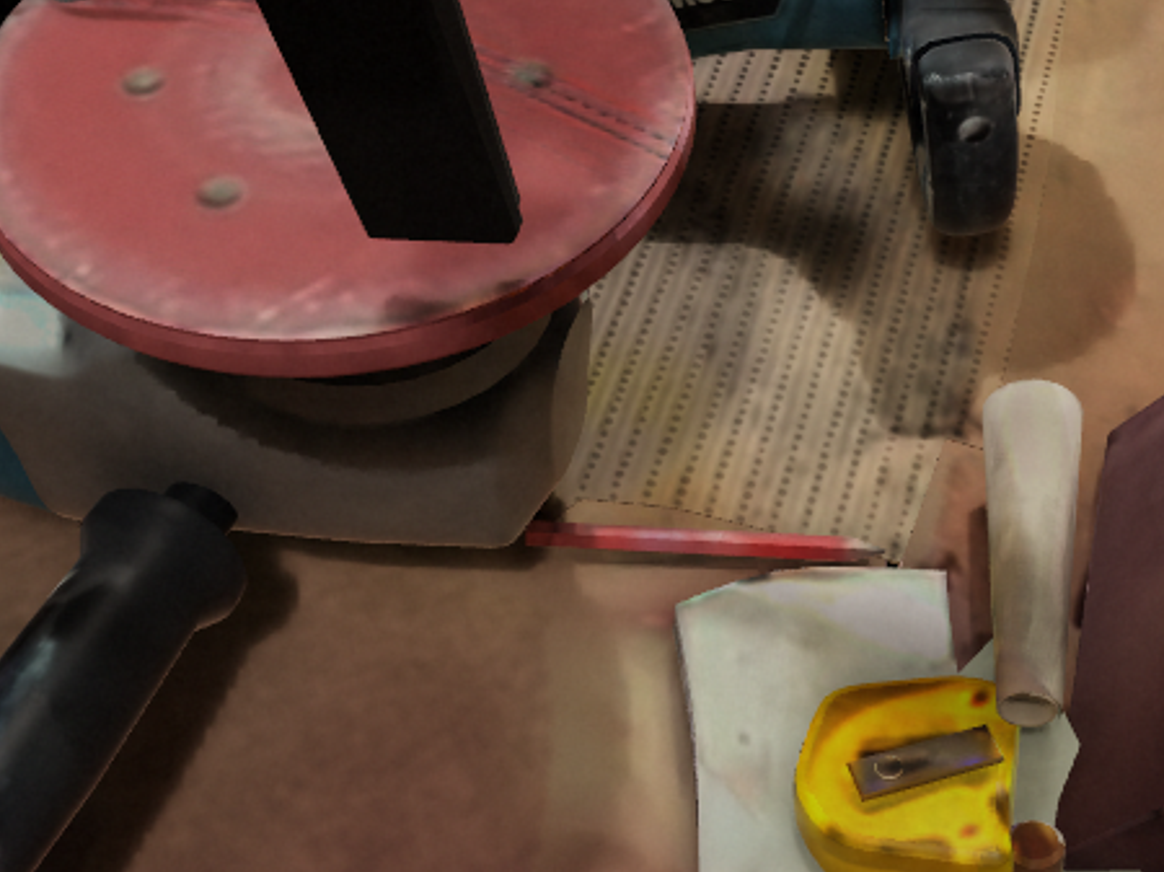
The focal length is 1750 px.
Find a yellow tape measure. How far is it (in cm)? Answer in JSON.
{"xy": [940, 831], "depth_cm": 40.3}
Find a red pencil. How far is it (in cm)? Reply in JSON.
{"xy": [609, 534], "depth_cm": 47.2}
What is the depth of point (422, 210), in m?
0.231
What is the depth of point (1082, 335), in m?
0.537
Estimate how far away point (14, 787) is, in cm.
35.9
